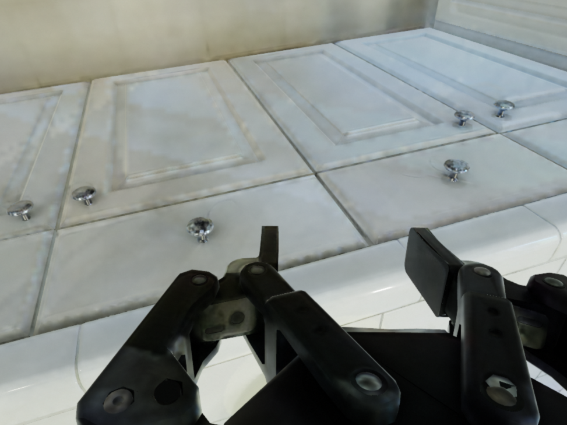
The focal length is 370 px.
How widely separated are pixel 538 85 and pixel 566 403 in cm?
82.3

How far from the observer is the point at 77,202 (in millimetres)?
479

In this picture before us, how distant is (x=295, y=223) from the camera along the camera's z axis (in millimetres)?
432

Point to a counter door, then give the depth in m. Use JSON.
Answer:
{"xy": [200, 120], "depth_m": 0.669}

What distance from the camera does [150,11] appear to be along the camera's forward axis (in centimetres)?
94.4

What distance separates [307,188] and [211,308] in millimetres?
384

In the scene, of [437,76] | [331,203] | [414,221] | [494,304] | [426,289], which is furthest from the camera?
[437,76]

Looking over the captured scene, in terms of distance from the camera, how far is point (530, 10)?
854 millimetres

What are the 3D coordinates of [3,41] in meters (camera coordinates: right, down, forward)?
(-0.684, -0.416, 0.872)

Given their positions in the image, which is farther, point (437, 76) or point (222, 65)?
point (222, 65)

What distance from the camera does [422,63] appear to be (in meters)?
0.863

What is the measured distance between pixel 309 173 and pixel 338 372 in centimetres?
46.0

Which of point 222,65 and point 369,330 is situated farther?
point 222,65

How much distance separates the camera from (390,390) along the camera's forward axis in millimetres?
71

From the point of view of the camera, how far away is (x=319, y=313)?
3.69 inches

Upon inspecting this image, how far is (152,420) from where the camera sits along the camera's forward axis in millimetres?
68

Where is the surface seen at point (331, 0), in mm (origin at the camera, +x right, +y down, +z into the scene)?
(136, -608, 1086)

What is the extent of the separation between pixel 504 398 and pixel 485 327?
0.89 inches
